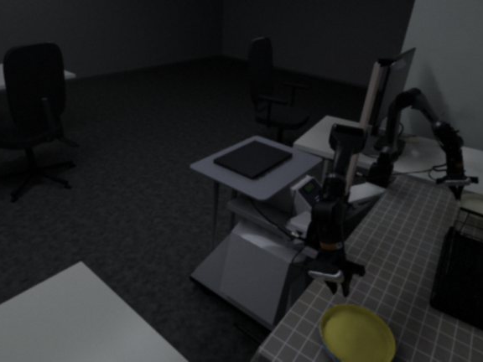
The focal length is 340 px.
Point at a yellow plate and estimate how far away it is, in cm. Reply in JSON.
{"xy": [369, 333], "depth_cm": 87.7}
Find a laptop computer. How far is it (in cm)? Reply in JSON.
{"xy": [246, 160], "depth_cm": 156.0}
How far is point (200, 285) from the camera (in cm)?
185.1
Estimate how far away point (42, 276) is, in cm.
193.7
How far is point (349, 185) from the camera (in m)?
1.340
